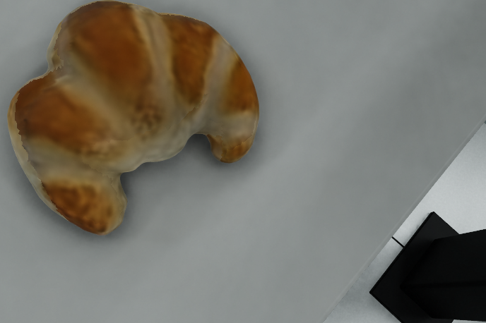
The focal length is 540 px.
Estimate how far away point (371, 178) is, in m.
0.247
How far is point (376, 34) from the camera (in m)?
0.271
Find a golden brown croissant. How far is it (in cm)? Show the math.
Position in the image: (156, 72)
Edge pixels: (19, 162), (229, 43)
Size in pixels = √((229 - 19)² + (162 - 43)²) = 241 px
Real size ≈ 9.9 cm
Depth = focal length × real size / size in pixels = 540 × 9.9 / 241 = 22.2 cm
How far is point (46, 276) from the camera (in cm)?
21.8
